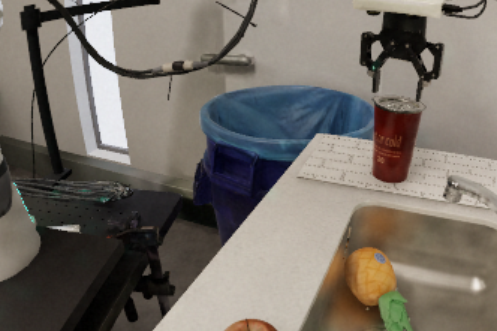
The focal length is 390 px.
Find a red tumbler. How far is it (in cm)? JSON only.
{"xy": [401, 129], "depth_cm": 63.6}
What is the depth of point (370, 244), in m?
0.70
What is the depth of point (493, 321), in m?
0.54
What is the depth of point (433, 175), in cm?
71.9
